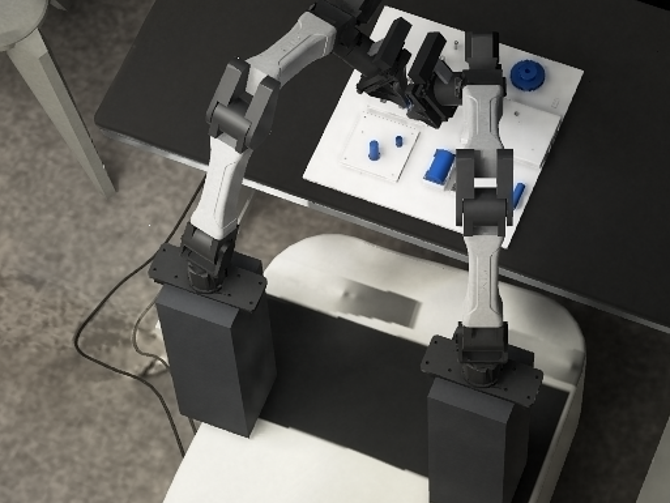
How much distance separates the camera from point (583, 427)? [feet] Digits only.
=> 16.7
I'm trying to tell which is farther from the camera, point (33, 220) or the large blue gear at (520, 72).
=> point (33, 220)
In the actual world, the large blue gear at (520, 72) is how far from point (154, 199)? [feet] Digits only.
=> 3.6
If you stretched a string from the stool at (11, 26) straight to the wide blue cylinder at (439, 161), how long would it be? [feet] Digits only.
=> 3.5
Estimate the true distance between point (123, 271) and point (33, 220). [feet] Digits only.
=> 0.8
Between point (583, 427) and point (631, 439), what's the distance? [feet] Digits only.
=> 0.3
Let me know the depth of the wide blue cylinder at (439, 161). [feet] Digits only.
=> 14.6
What distance is point (362, 161) from the camera at? [feet] Digits only.
=> 14.7
